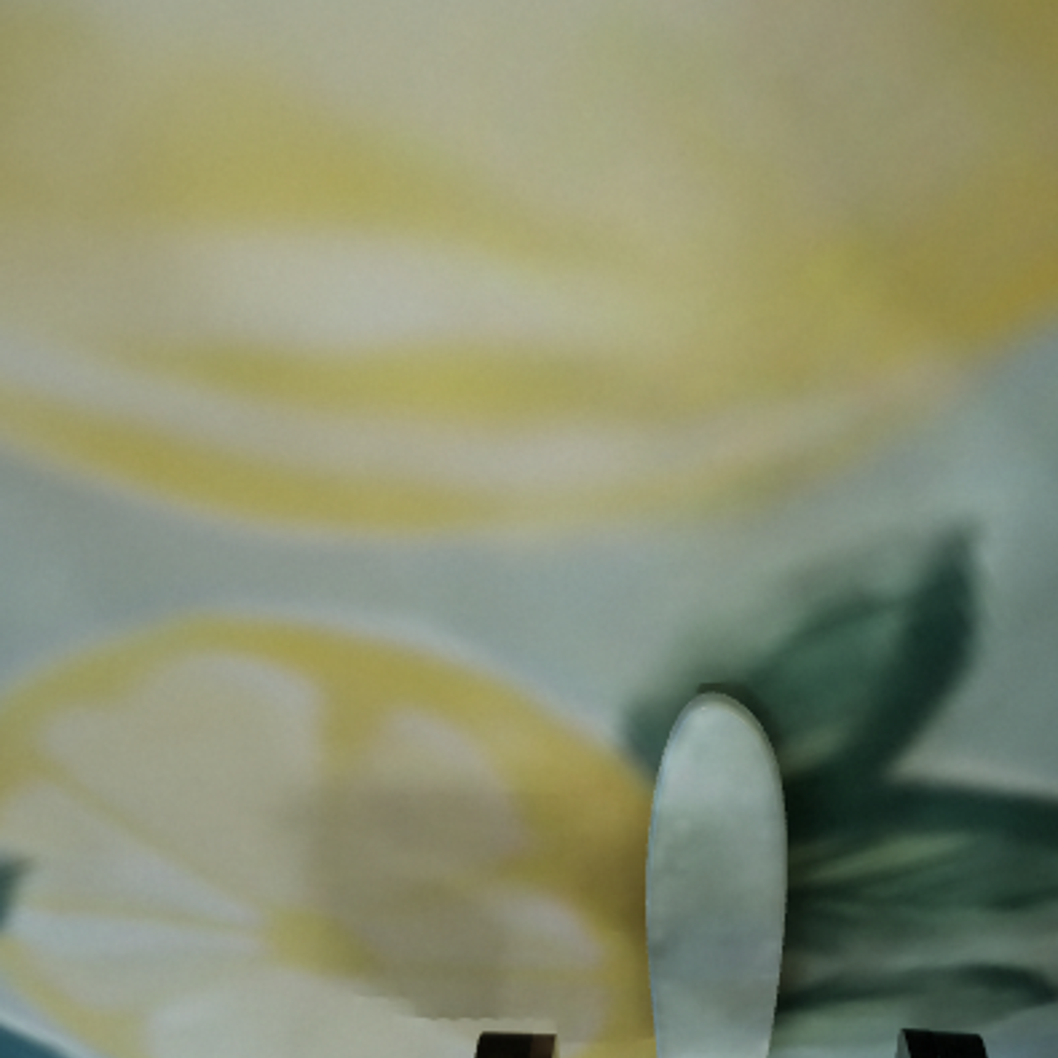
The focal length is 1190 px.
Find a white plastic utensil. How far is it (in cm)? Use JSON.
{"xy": [737, 804], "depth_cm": 9.7}
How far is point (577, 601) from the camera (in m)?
0.09
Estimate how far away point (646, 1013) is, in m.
0.12
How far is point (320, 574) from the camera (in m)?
0.09
